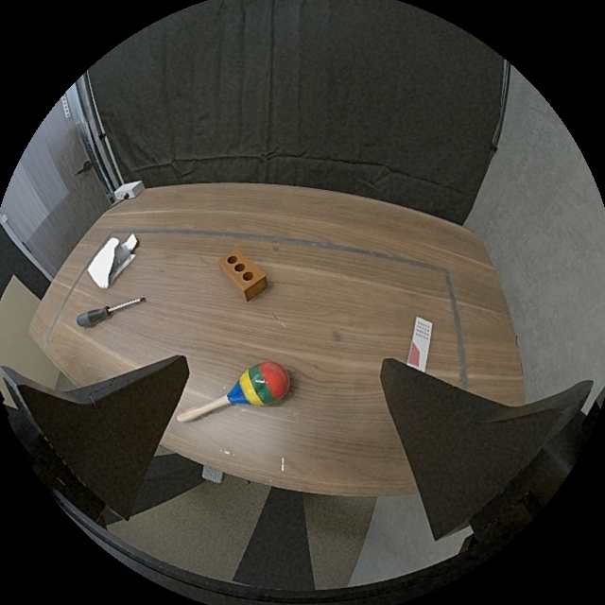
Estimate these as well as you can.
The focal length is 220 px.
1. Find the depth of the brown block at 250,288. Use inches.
14.8in.
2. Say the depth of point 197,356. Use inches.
13.3in.
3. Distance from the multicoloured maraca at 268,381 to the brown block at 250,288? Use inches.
6.8in.
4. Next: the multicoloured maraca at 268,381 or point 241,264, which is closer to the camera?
The multicoloured maraca at 268,381.
